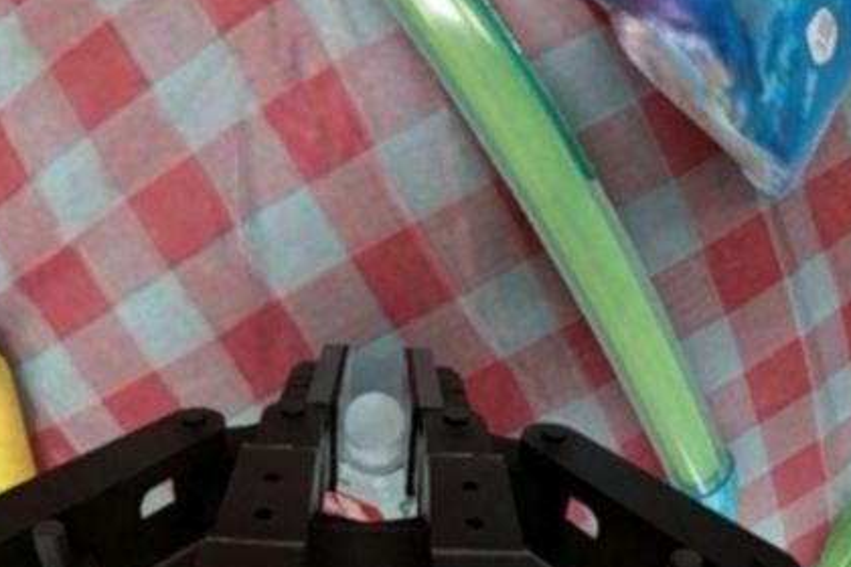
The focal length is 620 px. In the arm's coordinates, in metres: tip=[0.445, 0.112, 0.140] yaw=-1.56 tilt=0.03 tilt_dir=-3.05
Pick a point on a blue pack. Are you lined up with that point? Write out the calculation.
Blue pack: at (746, 25)
Spot straight below the gripper: (379, 301)
Offset right in the picture ≈ 0.103 m
Offset up in the picture ≈ 0.105 m
Picture right, in the arm's axes = (cos(yaw), sin(yaw)) = (cos(-1.56), sin(-1.56)) = (0.011, -1.000)
Picture up, in the arm's axes = (-sin(yaw), cos(yaw)) = (1.000, 0.011)
Move = offset right * picture right + offset up * picture up = 0.103 * (0.011, -1.000) + 0.105 * (1.000, 0.011) = (0.106, -0.102) m
Goal = tip + move = (0.445, 0.112) + (0.106, -0.102) = (0.551, 0.010) m
Distance to move = sqrt(0.106^2 + (-0.102)^2) = 0.147 m
Lined up (within 0.02 m)? 0.147 >= 0.02, so no
